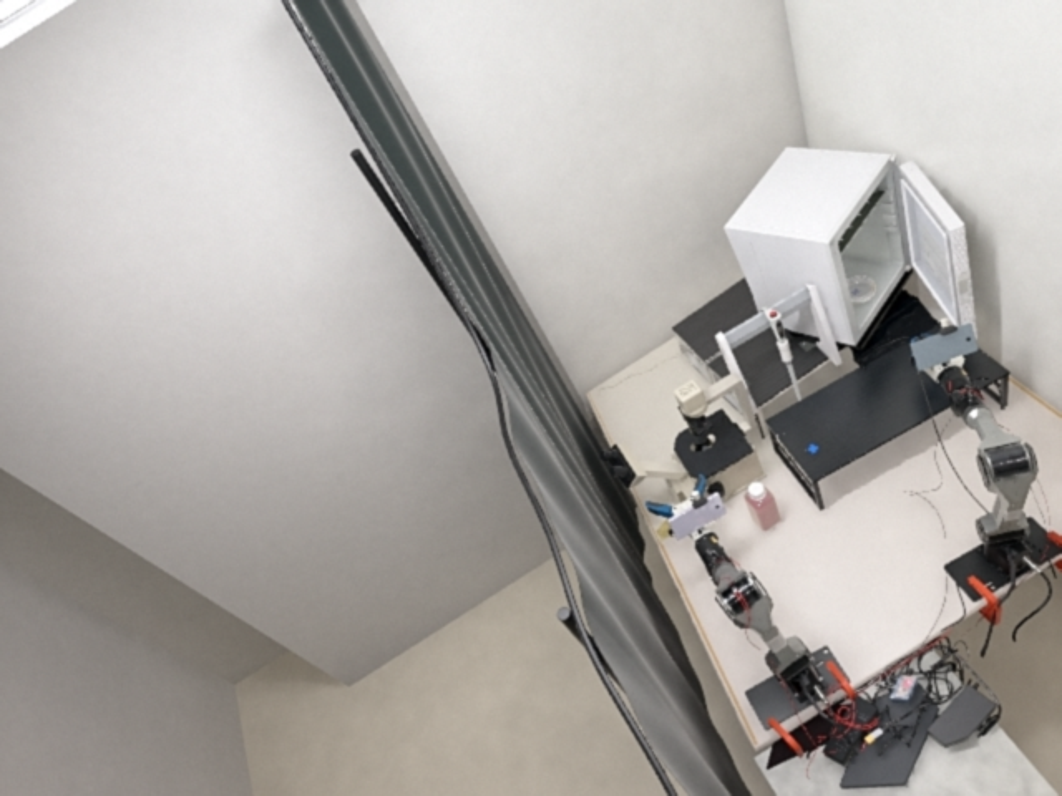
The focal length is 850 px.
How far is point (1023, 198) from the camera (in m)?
1.838
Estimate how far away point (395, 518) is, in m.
2.860
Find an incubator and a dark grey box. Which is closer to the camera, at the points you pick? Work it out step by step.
Incubator: pixel (820, 206), depth ≈ 215.4 cm
Dark grey box: pixel (949, 725), depth ≈ 188.4 cm
Comparison: 188.4 < 215.4
Closer: dark grey box
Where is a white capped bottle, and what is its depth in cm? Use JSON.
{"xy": [762, 503], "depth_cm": 220.6}
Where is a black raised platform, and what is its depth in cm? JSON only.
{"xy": [862, 402], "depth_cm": 225.3}
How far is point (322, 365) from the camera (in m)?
2.350
